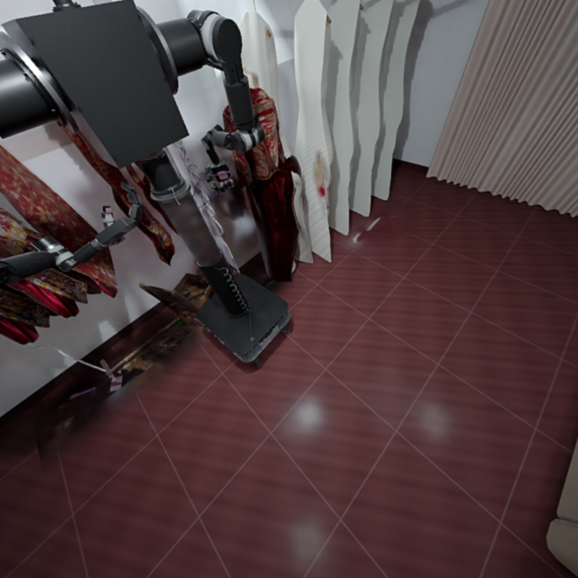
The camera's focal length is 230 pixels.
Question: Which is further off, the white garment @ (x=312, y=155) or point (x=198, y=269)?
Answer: point (x=198, y=269)

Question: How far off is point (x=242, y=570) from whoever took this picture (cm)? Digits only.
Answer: 127

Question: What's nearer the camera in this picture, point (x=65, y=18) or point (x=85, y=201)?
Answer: point (x=65, y=18)

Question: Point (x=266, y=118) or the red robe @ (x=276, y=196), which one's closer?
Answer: point (x=266, y=118)

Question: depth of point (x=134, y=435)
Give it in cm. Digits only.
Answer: 173

